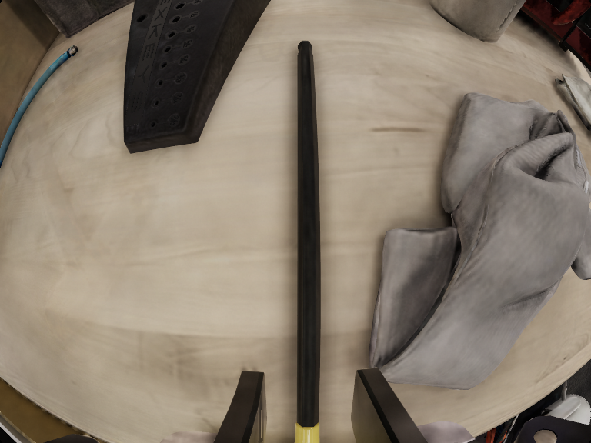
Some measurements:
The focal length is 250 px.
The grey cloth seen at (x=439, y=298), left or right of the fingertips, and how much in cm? right by 7.5 centimetres
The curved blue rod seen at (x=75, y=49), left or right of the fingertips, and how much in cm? left by 29.4 centimetres
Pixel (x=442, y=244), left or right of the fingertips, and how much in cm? right by 7.2 centimetres
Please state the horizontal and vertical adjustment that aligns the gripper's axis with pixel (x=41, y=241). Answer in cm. left by 22.6 centimetres, up by 4.3 centimetres
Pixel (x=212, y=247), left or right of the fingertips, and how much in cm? left by 5.1 centimetres
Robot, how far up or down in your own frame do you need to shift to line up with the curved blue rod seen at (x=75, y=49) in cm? up by 28.9 centimetres
